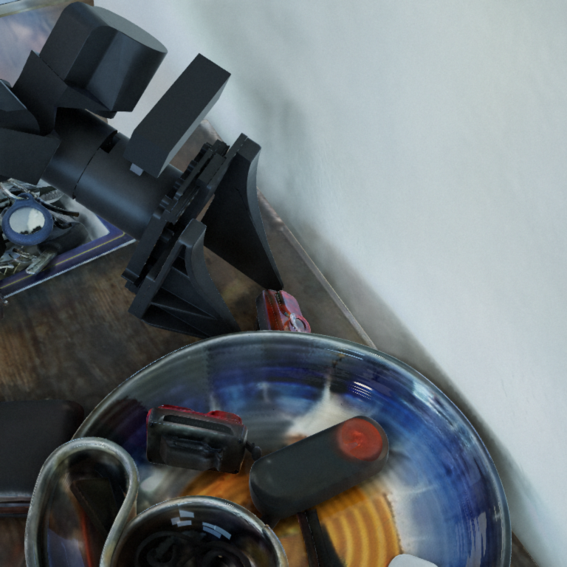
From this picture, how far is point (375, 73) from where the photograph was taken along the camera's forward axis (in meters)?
0.653

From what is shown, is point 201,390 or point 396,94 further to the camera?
point 201,390

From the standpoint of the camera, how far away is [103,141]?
2.361 feet

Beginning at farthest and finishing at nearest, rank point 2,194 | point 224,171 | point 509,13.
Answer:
point 2,194 > point 224,171 > point 509,13

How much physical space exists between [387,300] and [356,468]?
13.0cm

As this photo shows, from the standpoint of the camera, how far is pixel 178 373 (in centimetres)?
71.4

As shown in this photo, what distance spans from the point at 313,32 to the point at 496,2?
0.213 m

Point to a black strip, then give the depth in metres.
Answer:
[311,528], 0.655 metres

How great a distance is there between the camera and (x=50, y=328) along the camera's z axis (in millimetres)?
789

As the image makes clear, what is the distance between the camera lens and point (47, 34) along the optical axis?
2.404 metres

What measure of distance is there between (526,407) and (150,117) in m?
0.281

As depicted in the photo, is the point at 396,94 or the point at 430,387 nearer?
the point at 396,94

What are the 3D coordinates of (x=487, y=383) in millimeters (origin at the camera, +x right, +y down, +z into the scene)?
(123, 60, 648)

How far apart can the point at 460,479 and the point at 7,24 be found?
2037 millimetres

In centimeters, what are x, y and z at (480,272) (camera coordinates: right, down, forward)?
(11.2, -0.6, 61.5)

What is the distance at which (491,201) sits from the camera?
58.0cm

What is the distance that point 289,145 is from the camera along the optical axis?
0.812 m

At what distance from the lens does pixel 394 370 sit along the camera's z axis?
0.706 meters
